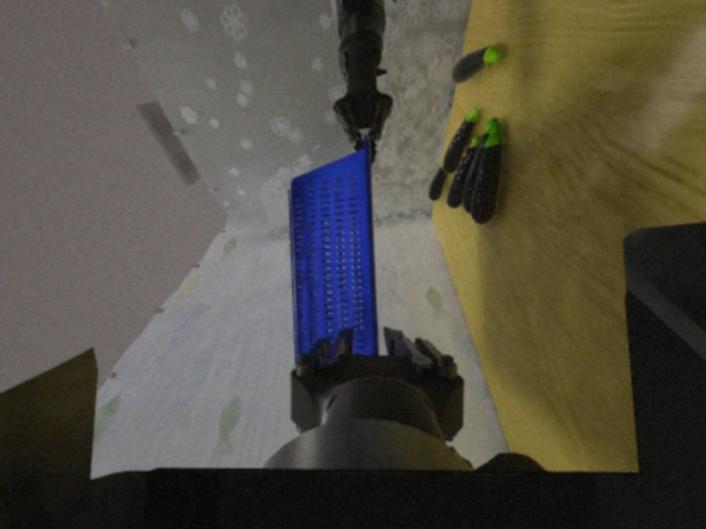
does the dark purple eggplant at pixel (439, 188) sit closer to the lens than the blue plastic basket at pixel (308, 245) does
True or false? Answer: false
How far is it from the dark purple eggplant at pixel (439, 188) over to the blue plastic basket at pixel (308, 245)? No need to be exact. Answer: roughly 0.56 metres
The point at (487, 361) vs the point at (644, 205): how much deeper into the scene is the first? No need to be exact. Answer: roughly 0.27 metres
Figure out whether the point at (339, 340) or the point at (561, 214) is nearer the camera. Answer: the point at (339, 340)
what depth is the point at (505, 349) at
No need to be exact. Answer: roughly 0.39 metres
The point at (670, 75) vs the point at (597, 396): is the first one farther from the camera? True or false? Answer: false
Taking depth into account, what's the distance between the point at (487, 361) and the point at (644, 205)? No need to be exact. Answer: roughly 0.37 metres
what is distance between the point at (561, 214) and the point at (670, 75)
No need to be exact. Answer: roughly 0.13 metres
